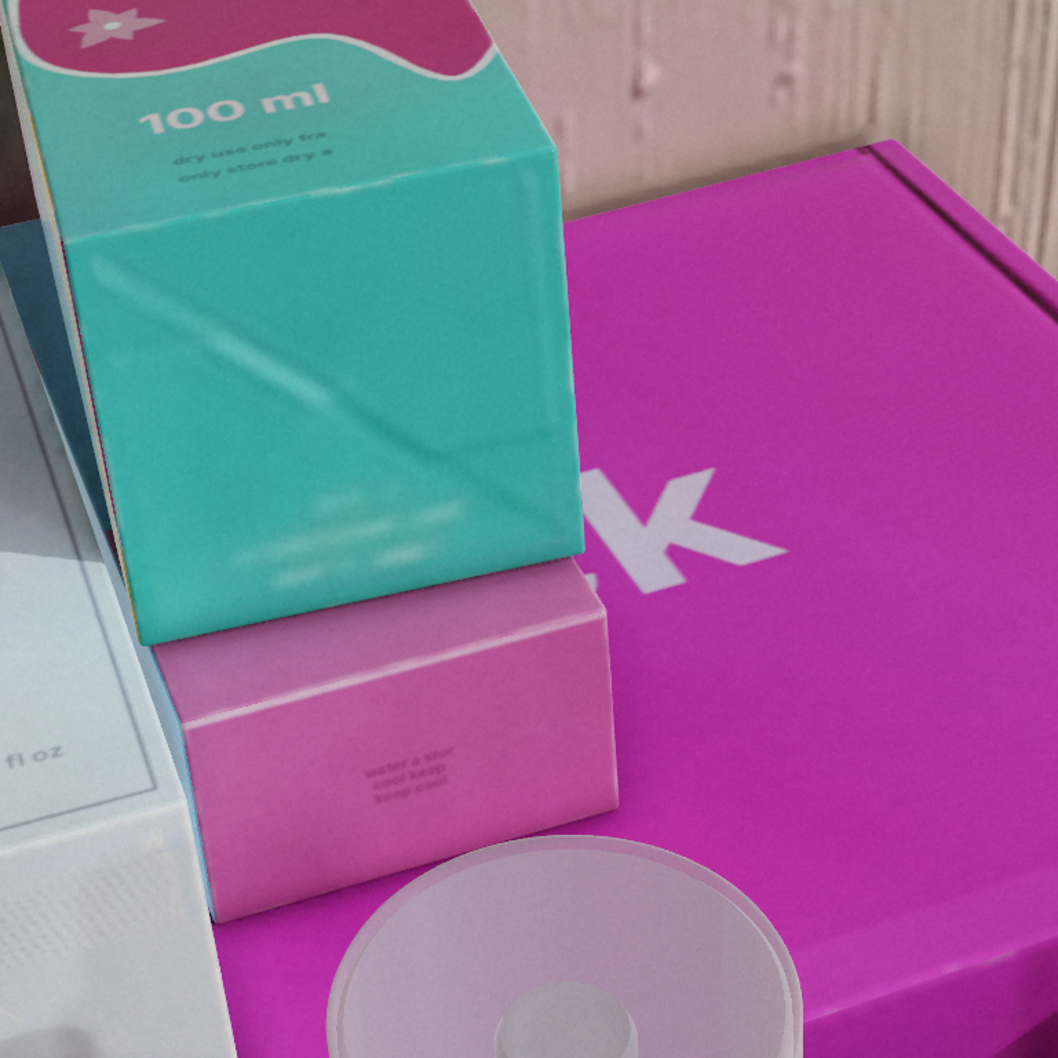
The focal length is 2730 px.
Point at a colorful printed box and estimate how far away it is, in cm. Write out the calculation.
Position in the image: (317, 325)
Edge pixels: (64, 325), (561, 220)
Apparent span = √((561 − 64)² + (325 − 220)²) = 508 px
True span ≈ 6.5 cm
Depth = focal length × true span / apparent span = 2730 × 6.5 / 508 = 34.9 cm
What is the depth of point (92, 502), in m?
0.406
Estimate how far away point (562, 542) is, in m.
0.383
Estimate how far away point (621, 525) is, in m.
0.455
